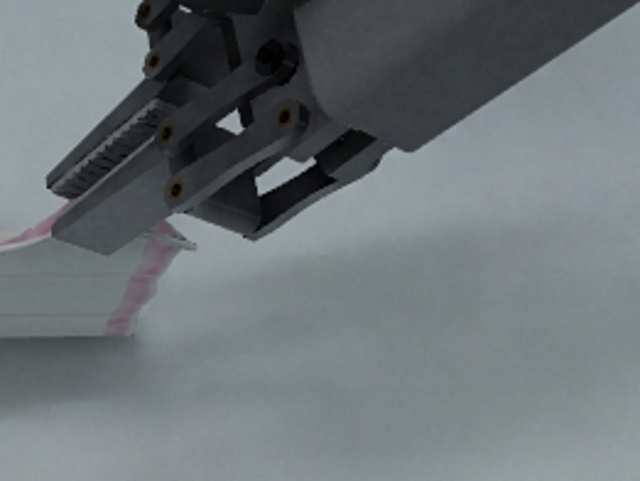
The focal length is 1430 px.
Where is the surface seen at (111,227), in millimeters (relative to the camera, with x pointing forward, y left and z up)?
(446, 65, 4)

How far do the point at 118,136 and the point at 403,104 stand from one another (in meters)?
0.11

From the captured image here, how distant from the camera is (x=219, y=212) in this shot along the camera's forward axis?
1.329 ft

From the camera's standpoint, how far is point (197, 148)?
0.41 meters

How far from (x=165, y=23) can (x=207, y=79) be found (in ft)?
0.07

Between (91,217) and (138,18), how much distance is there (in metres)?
0.06

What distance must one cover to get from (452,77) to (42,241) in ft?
0.54

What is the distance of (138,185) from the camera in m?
0.43

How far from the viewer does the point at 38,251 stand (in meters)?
0.48

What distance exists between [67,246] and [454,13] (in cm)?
19.3

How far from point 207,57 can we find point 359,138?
7.5 centimetres

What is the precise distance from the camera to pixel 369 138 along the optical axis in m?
0.38

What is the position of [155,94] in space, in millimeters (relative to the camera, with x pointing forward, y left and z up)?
(429, 50, 44)

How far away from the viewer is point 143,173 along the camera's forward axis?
42.2 cm

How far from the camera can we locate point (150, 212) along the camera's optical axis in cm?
44.2

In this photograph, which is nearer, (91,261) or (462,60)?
(462,60)

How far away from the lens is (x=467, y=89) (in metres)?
0.36

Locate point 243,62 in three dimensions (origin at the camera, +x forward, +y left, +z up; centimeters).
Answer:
(39.4, 2.1, 4.9)

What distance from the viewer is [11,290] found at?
516mm
